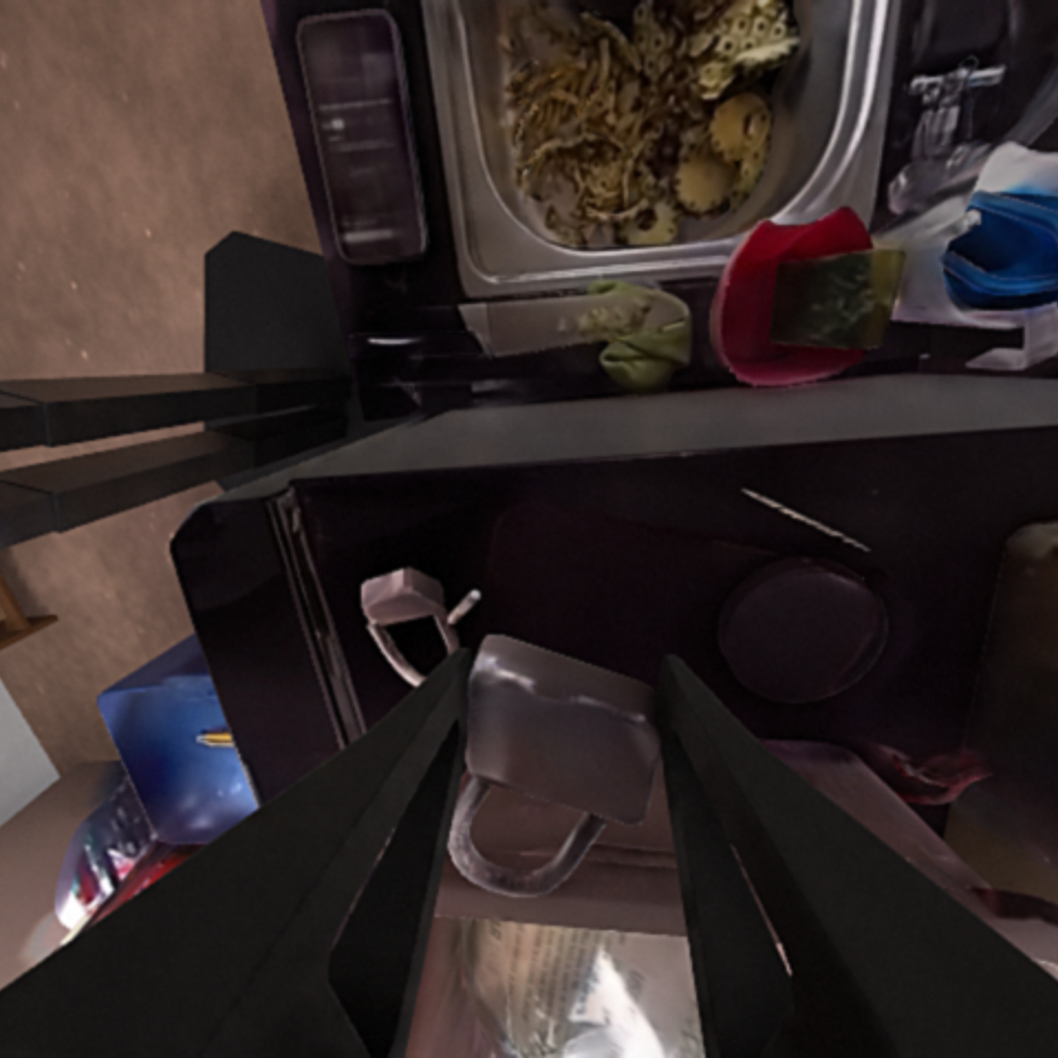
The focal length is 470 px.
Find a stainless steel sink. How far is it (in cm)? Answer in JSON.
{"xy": [843, 164], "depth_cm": 39.6}
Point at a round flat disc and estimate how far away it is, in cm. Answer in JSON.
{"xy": [823, 644], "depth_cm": 20.4}
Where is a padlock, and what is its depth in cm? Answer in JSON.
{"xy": [605, 730], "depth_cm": 10.0}
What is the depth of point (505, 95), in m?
0.496
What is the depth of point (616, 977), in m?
0.189
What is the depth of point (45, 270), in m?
1.260
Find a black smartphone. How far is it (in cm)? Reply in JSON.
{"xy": [386, 214], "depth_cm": 41.0}
